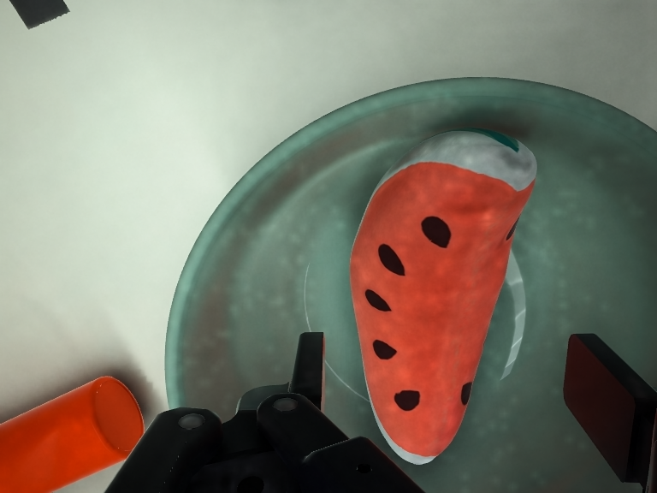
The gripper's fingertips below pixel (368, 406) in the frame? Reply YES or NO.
NO.

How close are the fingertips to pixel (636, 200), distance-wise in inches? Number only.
2.8

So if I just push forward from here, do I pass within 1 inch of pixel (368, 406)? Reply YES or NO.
NO.

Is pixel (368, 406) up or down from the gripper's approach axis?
down

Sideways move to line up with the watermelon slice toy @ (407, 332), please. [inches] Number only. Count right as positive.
-0.3

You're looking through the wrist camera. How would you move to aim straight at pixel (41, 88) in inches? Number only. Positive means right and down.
-5.8, -2.9

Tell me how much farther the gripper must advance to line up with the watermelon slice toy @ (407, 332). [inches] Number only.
0.9

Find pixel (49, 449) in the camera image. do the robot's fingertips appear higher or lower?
Higher.

